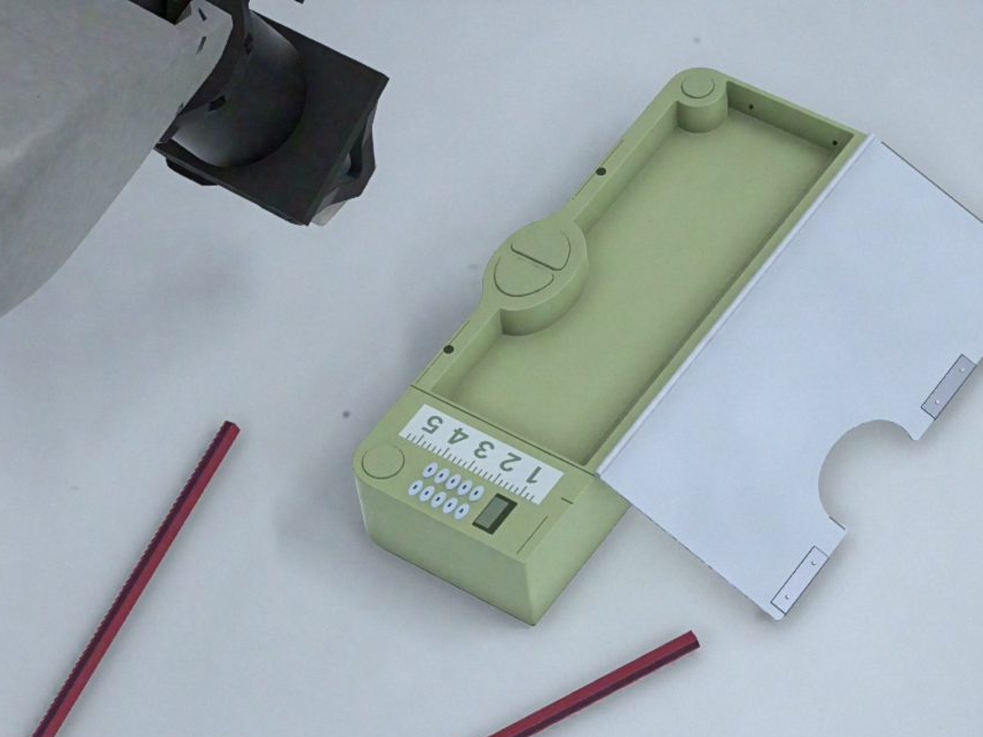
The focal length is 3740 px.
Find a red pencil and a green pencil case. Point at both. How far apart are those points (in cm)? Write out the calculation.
Red pencil: at (612, 681), depth: about 145.1 cm
Green pencil case: at (740, 377), depth: about 149.1 cm
Offset across the image: about 13.2 cm
Depth offset = 149.1 - 145.1 = 4.0 cm
Distance = sqrt(offset across the image^2 + depth offset^2) = sqrt(13.2^2 + 4.0^2) = 13.8 cm
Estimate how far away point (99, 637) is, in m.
1.501
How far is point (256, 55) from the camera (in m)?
1.400
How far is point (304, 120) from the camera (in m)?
1.442
